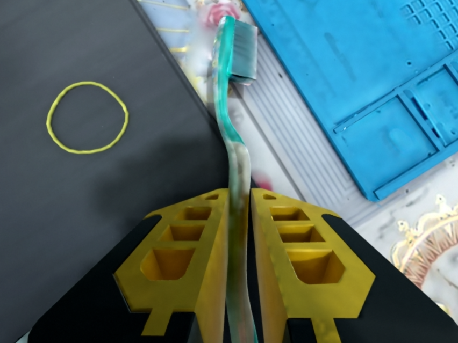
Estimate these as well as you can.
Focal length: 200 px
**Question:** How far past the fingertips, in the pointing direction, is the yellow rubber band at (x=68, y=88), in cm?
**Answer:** approx. 4.7 cm

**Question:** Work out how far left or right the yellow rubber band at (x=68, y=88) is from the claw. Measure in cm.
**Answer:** left by 10.3 cm

